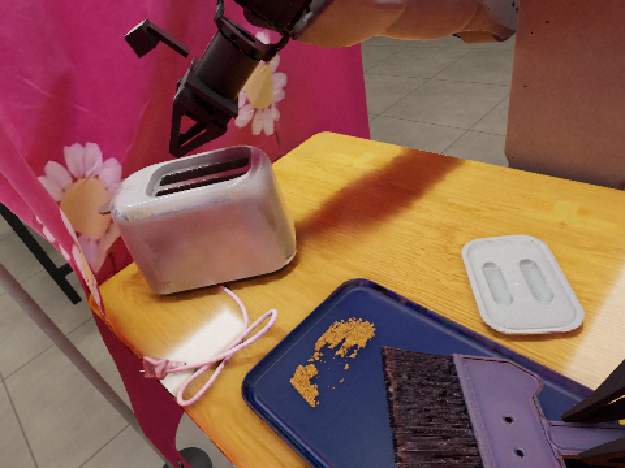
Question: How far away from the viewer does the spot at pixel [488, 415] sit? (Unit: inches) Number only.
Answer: 13.6

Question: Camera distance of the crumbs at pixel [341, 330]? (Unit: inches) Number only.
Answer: 19.8

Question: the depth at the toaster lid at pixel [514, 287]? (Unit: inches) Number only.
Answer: 19.7

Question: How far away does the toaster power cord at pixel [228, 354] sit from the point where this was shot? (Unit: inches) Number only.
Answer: 19.2

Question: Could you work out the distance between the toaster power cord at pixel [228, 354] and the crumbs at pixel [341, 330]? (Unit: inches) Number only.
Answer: 5.4

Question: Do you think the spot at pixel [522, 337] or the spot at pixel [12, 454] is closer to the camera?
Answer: spot at pixel [522, 337]

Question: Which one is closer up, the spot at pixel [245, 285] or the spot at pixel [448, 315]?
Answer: spot at pixel [448, 315]

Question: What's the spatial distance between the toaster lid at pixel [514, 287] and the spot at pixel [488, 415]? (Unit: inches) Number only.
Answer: 7.9

